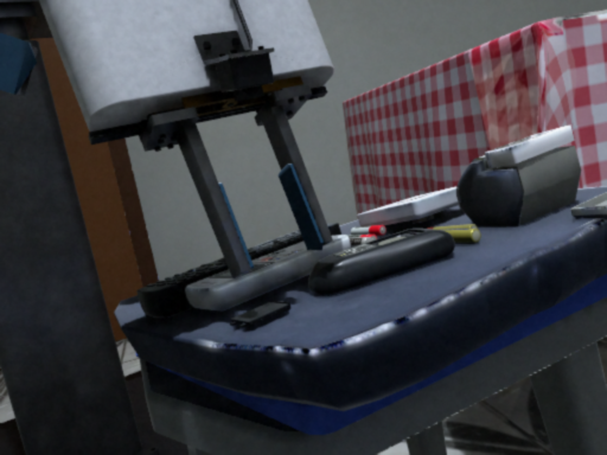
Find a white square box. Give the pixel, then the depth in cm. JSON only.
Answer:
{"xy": [422, 209], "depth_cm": 46.7}

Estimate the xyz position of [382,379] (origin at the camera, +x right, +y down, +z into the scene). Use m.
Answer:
(0.038, 0.073, 0.258)

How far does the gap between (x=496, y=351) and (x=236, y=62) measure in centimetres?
24.1

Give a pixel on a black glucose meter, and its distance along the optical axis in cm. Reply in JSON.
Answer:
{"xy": [414, 244], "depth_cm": 34.2}

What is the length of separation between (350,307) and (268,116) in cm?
13.2

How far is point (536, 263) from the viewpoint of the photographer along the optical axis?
1.010 feet

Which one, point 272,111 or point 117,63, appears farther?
point 272,111

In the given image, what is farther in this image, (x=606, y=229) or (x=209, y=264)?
(x=209, y=264)

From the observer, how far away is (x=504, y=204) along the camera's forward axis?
0.385 m

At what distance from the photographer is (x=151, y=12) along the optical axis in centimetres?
30.3

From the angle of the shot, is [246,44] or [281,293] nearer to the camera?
[246,44]

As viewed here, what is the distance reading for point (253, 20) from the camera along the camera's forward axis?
329mm

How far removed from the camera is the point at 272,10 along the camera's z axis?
0.337 meters

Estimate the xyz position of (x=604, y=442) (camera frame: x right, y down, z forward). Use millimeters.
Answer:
(247, 177, 443)

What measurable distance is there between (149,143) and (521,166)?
0.818 ft

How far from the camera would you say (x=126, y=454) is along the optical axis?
0.753 meters

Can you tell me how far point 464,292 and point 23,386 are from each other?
24.43 inches

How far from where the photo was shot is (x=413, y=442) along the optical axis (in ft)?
2.226

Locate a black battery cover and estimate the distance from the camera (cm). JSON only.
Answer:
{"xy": [250, 319], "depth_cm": 30.7}

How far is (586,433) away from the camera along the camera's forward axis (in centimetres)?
43.5
